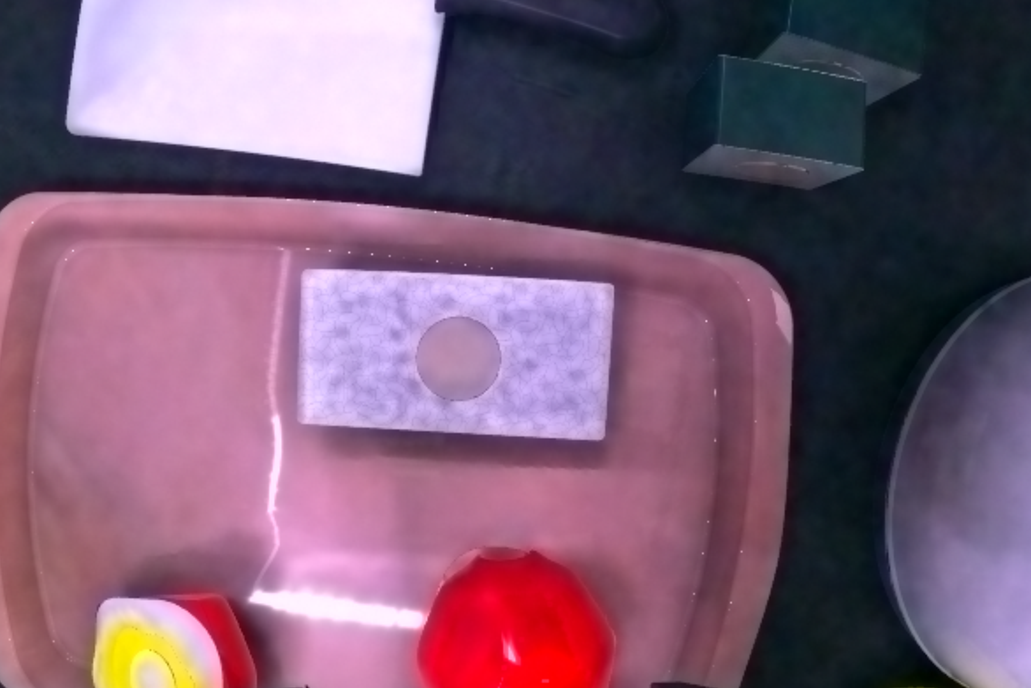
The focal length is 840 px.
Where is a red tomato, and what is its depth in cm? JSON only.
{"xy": [518, 662], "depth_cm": 19.5}
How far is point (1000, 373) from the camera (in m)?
0.17
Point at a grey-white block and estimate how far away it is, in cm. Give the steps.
Pixel: (468, 324)
Edge pixels: (299, 344), (610, 361)
Apparent size = √((610 − 299)² + (361 − 344)²) = 311 px
Real size ≈ 7.1 cm
Depth = focal length × real size / apparent size = 840 × 7.1 / 311 = 19.2 cm
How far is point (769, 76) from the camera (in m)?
0.17
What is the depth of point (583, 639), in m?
0.20
